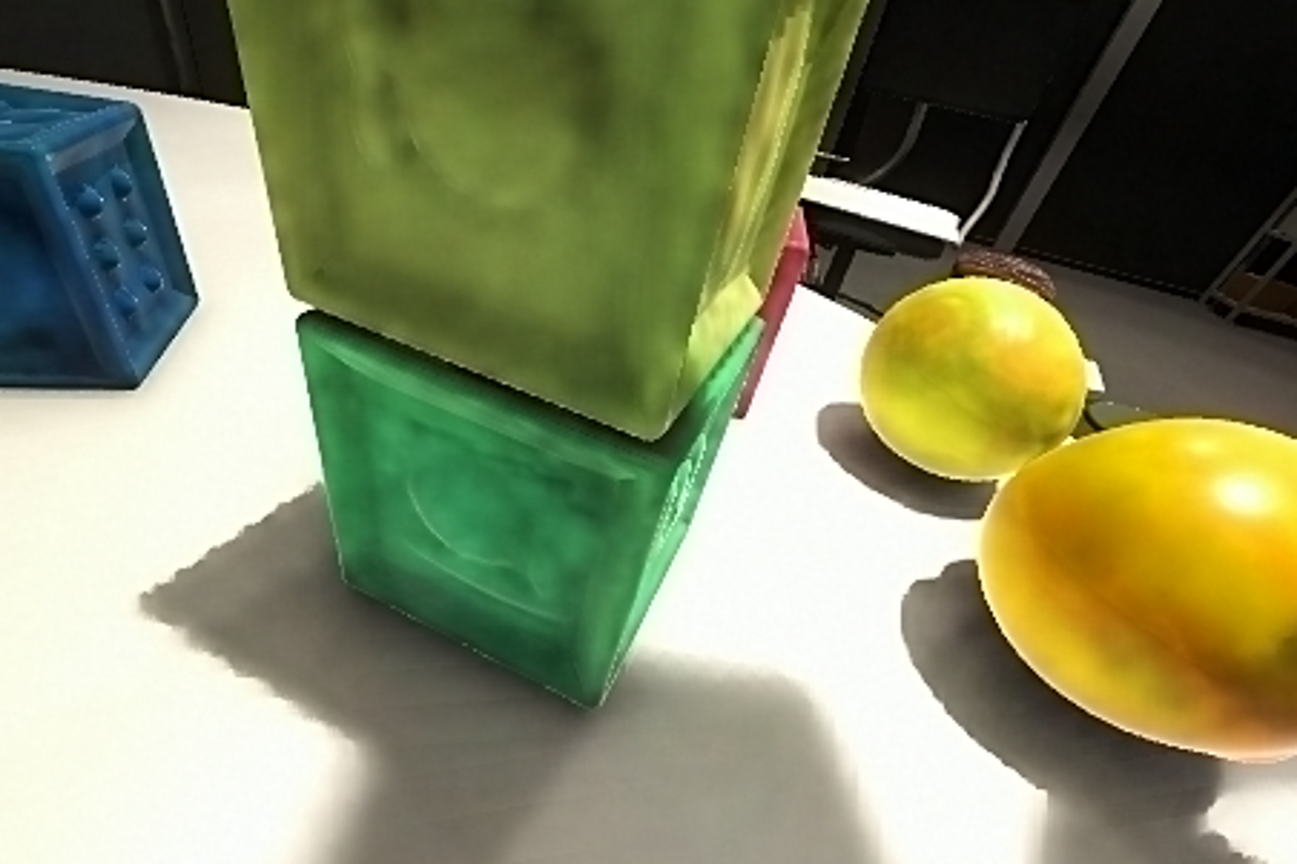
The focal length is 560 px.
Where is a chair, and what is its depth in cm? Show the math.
Location: (997, 38)
Opposite edges: (875, 47), (1025, 123)
Span in pixels = √((1025 - 875)² + (123 - 47)²) = 168 px
Real span ≈ 44.2 cm
Distance = focal length · real span / span in pixels = 560 · 44.2 / 168 = 147.3 cm
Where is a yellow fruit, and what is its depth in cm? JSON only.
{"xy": [1183, 641], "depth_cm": 8.1}
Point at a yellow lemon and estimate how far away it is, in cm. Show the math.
Location: (979, 411)
Opposite edges: (972, 279), (972, 479)
Span in pixels = 479 - 279 = 200 px
Real span ≈ 5.3 cm
Distance = focal length · real span / span in pixels = 560 · 5.3 / 200 = 14.8 cm
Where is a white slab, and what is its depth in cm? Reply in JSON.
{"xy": [945, 236], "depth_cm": 128.5}
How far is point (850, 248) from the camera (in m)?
1.530
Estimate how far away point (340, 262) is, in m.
0.069
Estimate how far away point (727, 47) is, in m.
0.040
